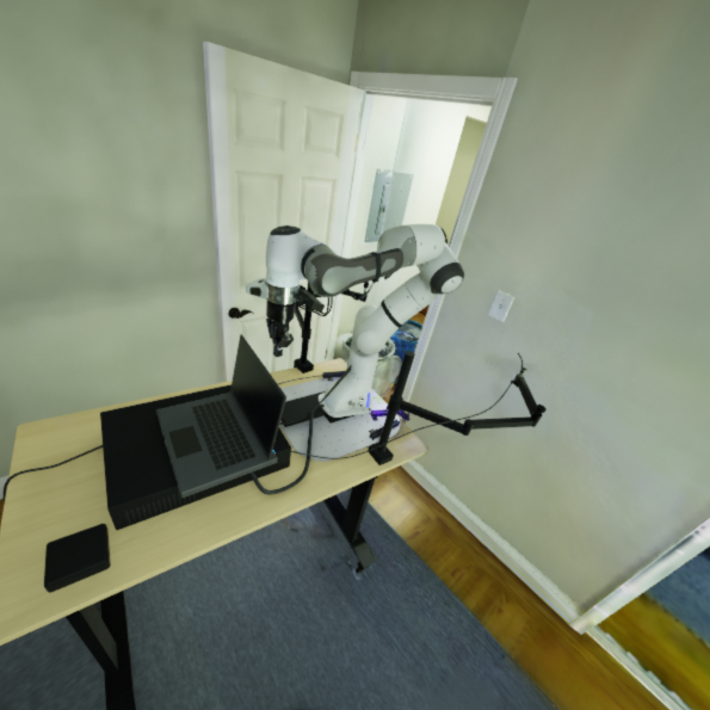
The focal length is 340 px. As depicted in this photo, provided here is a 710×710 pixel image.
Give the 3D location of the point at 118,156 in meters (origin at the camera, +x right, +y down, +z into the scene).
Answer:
(-0.964, -0.803, 1.401)

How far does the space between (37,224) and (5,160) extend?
0.219 metres

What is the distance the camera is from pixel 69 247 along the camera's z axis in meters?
1.434

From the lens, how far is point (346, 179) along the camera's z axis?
201.6cm

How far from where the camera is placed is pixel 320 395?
1.379m

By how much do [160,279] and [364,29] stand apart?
1608 mm

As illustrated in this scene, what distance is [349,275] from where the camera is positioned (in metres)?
0.806

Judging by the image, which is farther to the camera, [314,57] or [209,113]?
[314,57]

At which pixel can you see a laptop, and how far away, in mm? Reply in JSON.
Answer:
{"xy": [251, 419], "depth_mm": 1056}

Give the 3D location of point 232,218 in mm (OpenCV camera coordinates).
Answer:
(-609, -668, 1696)

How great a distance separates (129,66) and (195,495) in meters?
1.568

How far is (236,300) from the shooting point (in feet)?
6.346

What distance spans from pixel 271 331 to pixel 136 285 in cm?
113.9

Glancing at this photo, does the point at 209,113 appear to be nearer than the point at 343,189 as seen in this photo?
Yes

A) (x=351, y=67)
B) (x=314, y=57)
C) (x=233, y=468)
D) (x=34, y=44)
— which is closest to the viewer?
(x=233, y=468)

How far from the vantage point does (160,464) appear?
0.928 metres

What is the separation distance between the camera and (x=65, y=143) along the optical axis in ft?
4.206

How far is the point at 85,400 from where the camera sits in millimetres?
1774
